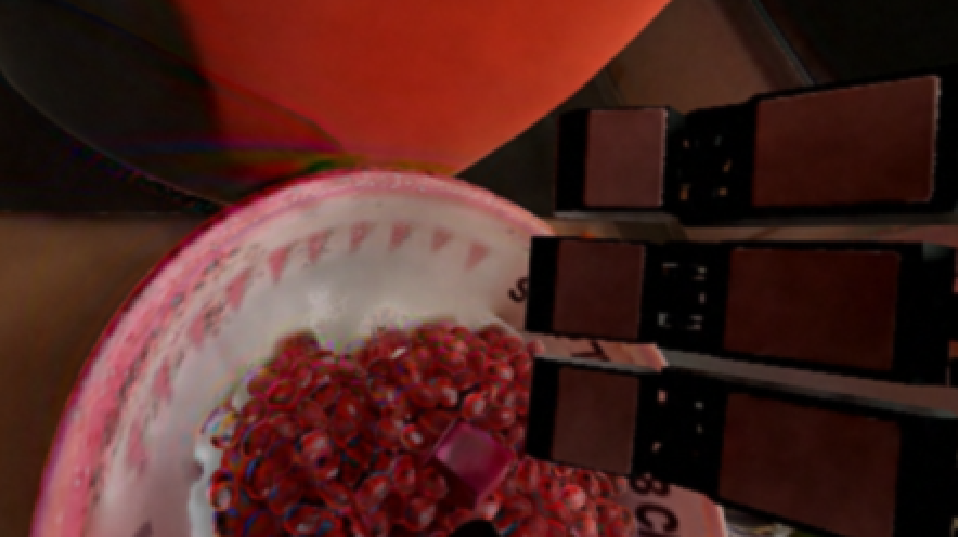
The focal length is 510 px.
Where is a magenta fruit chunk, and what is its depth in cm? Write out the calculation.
Position in the image: (467, 470)
Endpoints: (437, 444), (496, 489)
Apparent size = √((496 − 437)² + (489 − 444)²) = 74 px
Real size ≈ 2.1 cm
Distance from the camera = focal length × real size ÷ apparent size = 510 × 2.1 ÷ 74 = 14.5 cm
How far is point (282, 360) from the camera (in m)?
0.158
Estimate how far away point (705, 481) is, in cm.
12.3
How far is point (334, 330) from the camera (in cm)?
17.2
